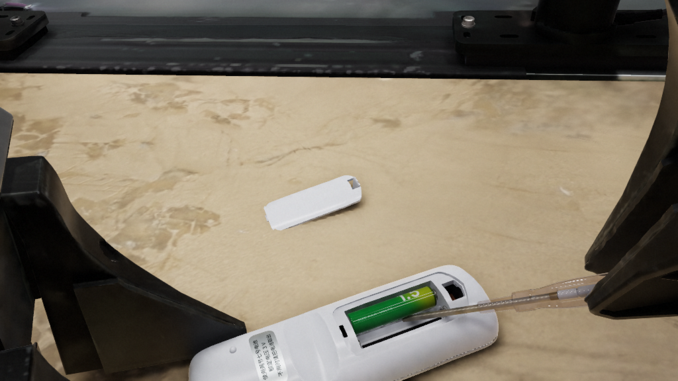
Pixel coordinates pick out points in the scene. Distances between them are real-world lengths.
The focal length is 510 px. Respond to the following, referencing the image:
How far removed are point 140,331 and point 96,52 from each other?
380mm

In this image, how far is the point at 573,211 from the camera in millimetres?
308

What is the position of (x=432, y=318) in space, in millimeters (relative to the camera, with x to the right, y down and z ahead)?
(45, 61, 245)

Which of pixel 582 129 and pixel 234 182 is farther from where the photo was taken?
pixel 582 129

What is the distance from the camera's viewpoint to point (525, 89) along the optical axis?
0.42m

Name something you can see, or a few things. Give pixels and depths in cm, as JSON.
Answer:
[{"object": "green battery", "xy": [396, 309], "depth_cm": 23.9}, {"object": "white battery cover", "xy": [305, 210], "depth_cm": 31.6}]

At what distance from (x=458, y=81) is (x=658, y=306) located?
0.29 m

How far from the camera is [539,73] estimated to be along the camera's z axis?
0.43 m

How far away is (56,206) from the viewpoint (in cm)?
17.0

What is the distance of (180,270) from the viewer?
0.29m

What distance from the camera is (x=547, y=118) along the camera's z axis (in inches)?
15.14

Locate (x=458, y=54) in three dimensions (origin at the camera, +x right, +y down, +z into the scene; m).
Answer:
(0.108, -0.123, 0.462)

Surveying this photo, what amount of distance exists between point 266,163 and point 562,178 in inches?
7.82

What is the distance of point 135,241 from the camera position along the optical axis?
12.12 inches

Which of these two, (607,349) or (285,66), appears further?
(285,66)

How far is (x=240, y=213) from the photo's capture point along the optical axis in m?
0.32

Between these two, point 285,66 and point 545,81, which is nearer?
point 545,81

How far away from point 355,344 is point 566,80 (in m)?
0.32
